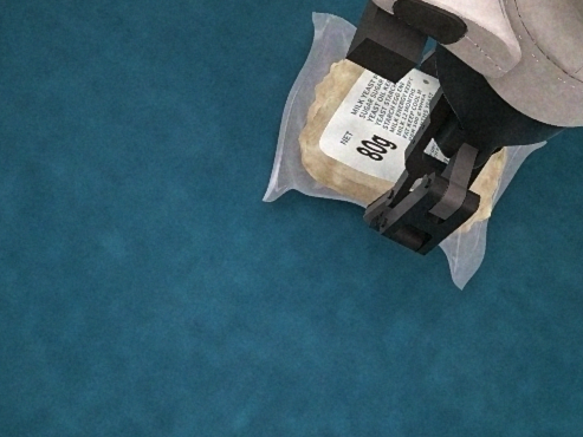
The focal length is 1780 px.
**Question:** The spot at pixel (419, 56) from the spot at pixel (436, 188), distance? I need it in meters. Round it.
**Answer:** 0.08 meters

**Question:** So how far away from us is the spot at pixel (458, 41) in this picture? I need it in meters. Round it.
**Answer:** 0.74 meters

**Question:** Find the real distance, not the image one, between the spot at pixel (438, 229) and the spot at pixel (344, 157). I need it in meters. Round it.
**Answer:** 0.08 meters

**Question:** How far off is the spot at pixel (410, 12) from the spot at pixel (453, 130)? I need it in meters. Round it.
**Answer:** 0.09 meters

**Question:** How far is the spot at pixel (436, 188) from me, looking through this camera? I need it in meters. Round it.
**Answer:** 0.80 meters

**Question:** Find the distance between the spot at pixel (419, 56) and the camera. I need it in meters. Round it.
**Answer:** 0.75 meters

